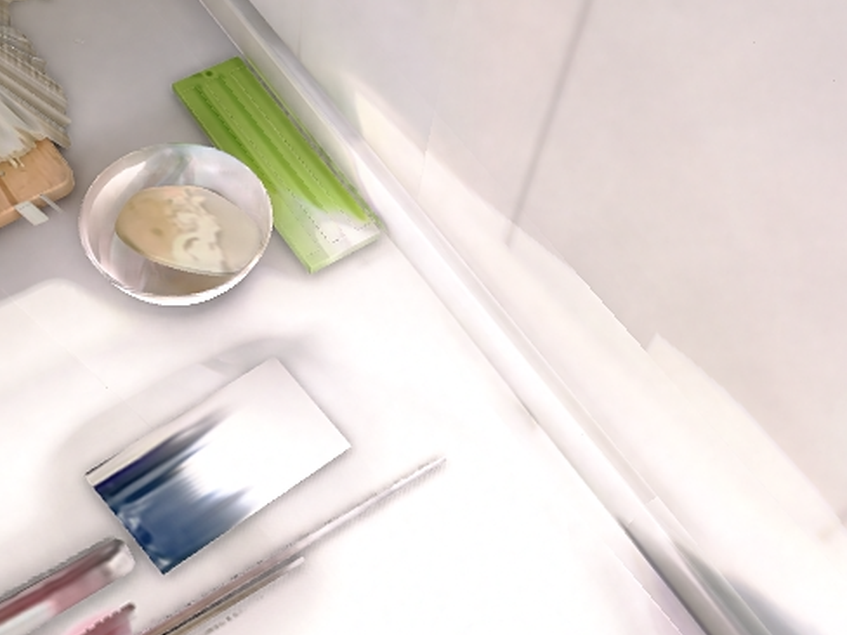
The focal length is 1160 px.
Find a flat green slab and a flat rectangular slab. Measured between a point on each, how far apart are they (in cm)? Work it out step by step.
Flat green slab: pixel (313, 189), depth ≈ 105.9 cm
Flat rectangular slab: pixel (219, 486), depth ≈ 88.9 cm
Difference in the image plane ≈ 23.4 cm
Depth difference = 105.9 - 88.9 = 17.0 cm
Total distance = √(difference in the image plane² + depth difference²) = √(23.4² + 17.0²) = 28.9 cm
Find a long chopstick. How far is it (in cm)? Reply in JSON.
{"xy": [190, 625], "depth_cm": 82.4}
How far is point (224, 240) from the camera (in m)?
0.95
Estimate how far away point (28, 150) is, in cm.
104.6
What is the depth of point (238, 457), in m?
0.91
